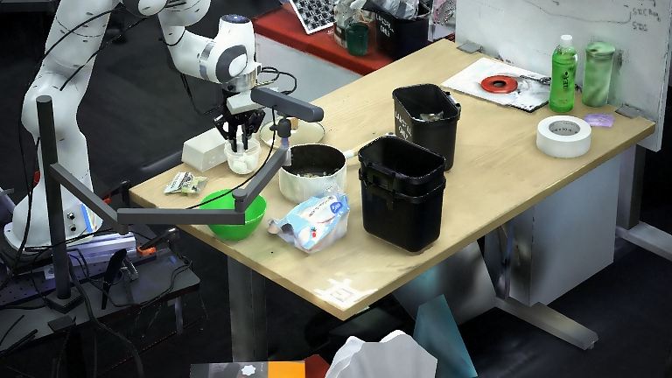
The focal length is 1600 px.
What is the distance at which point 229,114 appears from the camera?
3.866 metres

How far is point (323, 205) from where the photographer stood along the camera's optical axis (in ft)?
12.047

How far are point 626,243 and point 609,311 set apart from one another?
379 mm

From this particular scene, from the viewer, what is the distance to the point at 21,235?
360.1 cm

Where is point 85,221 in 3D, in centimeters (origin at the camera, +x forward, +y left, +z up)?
(362.1, 56.7, -7.4)

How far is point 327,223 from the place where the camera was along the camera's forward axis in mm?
3644

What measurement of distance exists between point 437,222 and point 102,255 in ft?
2.511

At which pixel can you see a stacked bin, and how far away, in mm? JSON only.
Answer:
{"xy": [427, 166], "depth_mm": 3634}

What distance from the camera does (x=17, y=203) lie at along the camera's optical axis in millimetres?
3900

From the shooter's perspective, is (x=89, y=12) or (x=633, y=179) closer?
(x=89, y=12)

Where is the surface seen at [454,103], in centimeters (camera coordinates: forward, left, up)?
(392.2, -29.1, 20.9)

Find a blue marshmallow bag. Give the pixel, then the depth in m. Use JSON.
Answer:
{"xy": [315, 214], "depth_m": 3.655}

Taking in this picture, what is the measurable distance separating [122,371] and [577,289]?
1.378m

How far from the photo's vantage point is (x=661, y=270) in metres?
4.897

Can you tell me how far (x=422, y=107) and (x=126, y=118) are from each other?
1.987 meters

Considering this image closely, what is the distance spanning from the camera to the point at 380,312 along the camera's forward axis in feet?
15.294

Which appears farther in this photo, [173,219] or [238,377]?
[238,377]

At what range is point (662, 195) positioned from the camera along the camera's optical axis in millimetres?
5275

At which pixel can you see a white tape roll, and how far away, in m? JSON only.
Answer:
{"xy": [557, 143], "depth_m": 3.991}

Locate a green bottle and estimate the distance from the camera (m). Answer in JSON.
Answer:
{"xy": [563, 75], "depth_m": 4.146}

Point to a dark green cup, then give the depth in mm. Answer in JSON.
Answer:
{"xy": [360, 46], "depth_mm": 4879}

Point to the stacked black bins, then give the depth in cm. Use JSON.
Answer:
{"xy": [392, 224], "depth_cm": 362.1}

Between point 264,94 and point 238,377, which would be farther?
point 238,377
